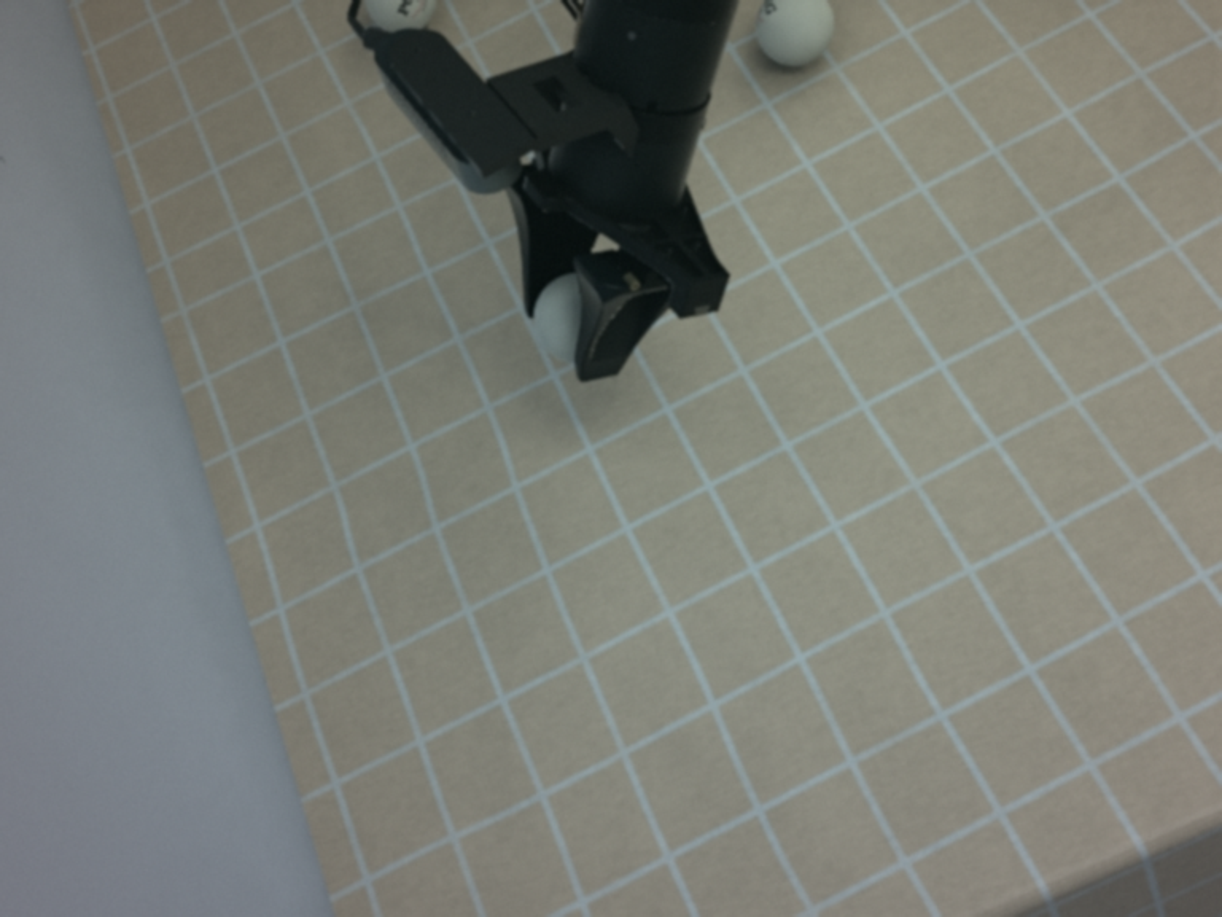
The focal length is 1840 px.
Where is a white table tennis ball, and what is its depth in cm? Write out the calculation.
Pixel: (801, 39)
Endpoints: (756, 32), (833, 32)
Apparent size = 833 − 756 = 77 px
Physical size ≈ 3.9 cm
Distance = focal length × physical size ÷ apparent size = 1840 × 3.9 ÷ 77 = 93.2 cm
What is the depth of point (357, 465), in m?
0.899
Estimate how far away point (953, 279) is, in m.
0.862
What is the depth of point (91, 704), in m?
0.616
